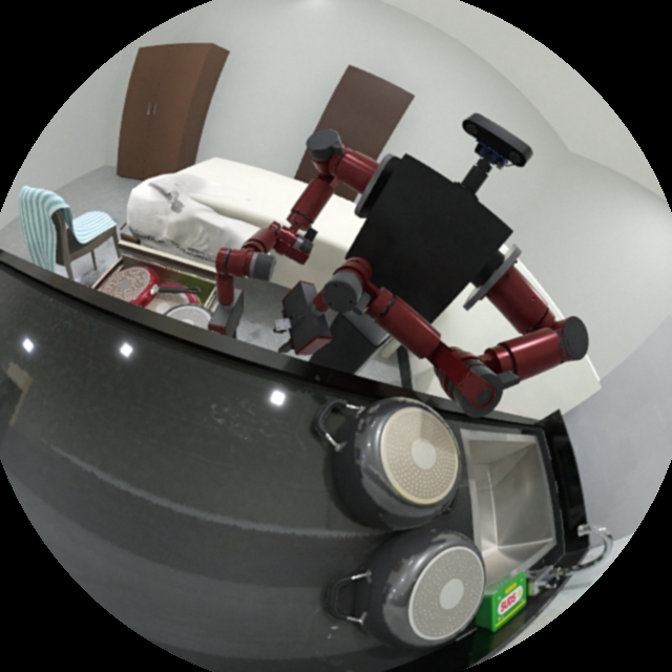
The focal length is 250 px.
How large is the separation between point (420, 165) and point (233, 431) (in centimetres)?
60.4

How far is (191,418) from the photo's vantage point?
0.302 m

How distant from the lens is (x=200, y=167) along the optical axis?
1.236 m

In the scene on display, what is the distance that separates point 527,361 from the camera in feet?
1.134

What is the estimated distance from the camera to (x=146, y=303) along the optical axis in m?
0.642

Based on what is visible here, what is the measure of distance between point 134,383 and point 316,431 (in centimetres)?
30.2

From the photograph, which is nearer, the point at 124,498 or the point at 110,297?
the point at 124,498

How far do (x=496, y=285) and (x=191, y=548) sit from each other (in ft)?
2.251

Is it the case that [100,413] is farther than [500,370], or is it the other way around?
[500,370]

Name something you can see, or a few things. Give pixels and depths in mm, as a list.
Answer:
- steel sink (500,491): 664 mm
- striped towel (93,223): 851 mm
- red frying pan (134,292): 620 mm

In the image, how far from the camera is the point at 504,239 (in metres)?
0.376

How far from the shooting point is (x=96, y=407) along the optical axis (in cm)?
22.9

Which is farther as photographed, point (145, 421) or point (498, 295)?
point (498, 295)

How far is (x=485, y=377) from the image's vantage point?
0.318 metres

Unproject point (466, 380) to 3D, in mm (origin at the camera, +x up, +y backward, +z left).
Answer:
(-64, -316, -188)

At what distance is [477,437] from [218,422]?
58.0cm

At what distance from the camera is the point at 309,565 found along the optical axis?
0.233m

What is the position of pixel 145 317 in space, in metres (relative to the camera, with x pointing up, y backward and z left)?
(0.032, -0.339, 0.332)
